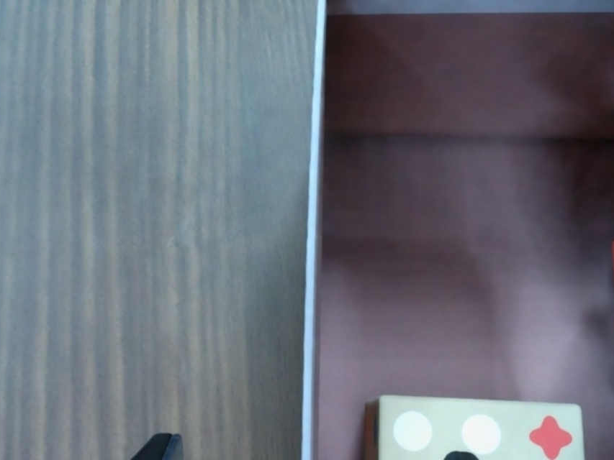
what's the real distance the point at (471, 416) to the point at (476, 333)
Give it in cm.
~5.8 cm
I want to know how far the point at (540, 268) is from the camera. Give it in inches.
~9.0 in
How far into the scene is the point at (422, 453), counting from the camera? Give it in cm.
~16.7 cm
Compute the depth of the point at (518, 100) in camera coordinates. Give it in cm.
~21.4 cm
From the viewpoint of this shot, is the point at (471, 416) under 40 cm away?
yes
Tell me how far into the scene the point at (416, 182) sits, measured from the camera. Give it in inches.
~9.4 in
